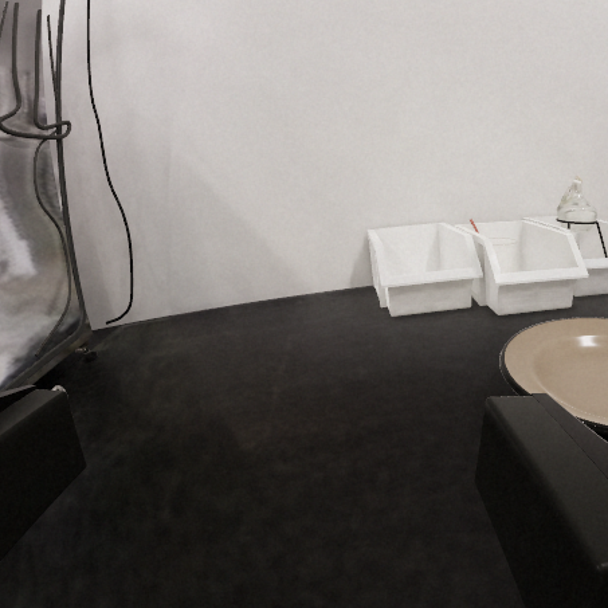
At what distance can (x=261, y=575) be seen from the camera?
22.9 centimetres

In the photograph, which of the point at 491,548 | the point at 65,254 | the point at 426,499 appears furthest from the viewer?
the point at 65,254

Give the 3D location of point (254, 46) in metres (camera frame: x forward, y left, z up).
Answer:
(0.721, 0.113, 0.517)

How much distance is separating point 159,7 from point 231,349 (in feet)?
2.431

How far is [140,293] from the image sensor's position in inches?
35.08

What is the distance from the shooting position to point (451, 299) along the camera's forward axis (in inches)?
24.86

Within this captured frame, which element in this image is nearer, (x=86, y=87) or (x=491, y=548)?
(x=491, y=548)

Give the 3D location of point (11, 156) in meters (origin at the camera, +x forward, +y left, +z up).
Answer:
(0.527, 0.473, 0.247)

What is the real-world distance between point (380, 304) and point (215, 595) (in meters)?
0.554

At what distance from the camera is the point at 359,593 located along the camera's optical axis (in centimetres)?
20.3

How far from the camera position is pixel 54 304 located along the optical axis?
24.60 inches

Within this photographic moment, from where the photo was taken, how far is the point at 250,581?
22.5 cm

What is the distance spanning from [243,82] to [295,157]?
0.193 meters

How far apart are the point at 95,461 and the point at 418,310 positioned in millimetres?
507

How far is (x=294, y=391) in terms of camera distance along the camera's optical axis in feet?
1.539

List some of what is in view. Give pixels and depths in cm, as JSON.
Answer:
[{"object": "empty white bin", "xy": [406, 266], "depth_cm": 82.5}, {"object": "clear glass flask", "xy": [569, 212], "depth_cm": 64.4}]

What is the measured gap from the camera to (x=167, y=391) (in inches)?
20.77
